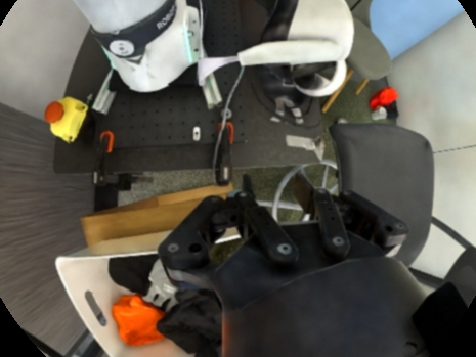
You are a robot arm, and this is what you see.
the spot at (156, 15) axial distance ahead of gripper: 1.9 in
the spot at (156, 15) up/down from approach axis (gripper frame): 7.1 in up
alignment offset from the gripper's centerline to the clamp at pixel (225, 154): 1.9 in left; 0.4 in down
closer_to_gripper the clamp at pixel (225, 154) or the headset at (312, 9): the clamp
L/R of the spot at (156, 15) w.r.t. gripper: left
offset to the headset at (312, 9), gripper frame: 1.9 in right; 7.1 in up; 1.3 in forward
